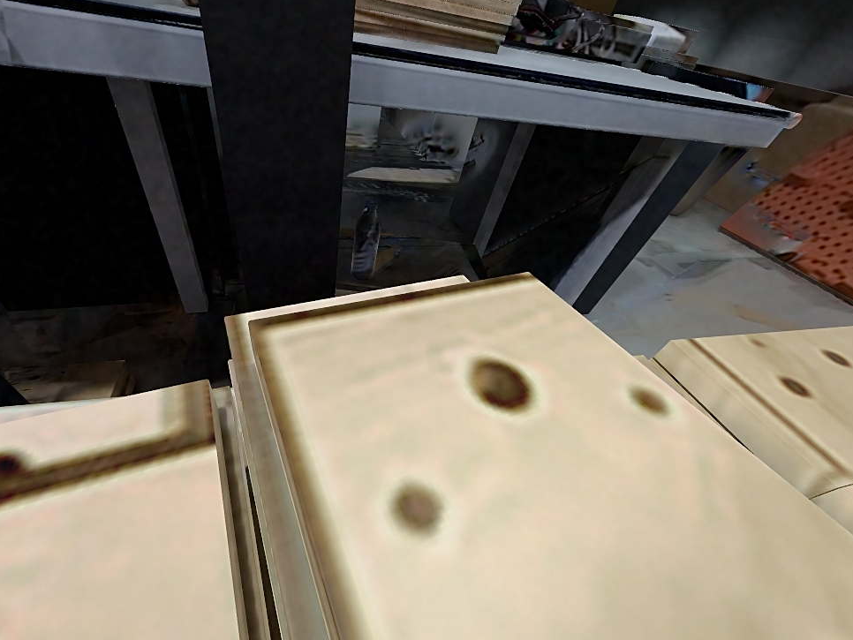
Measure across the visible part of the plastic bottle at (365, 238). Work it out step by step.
Physical span: about 19.7 cm
Endpoints: (359, 280), (370, 210)
Span in the image = sqrt((370 - 359)^2 + (280 - 210)^2) = 71 px
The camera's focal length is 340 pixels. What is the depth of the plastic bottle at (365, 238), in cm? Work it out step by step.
Distance from the camera = focal length * physical span / span in the image = 340 * 19.7 / 71 = 94.3 cm
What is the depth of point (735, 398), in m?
0.174
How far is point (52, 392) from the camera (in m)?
0.887
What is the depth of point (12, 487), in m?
0.074
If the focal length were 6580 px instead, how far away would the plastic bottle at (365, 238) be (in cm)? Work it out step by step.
Distance from the camera = focal length * physical span / span in the image = 6580 * 19.7 / 71 = 1825.7 cm
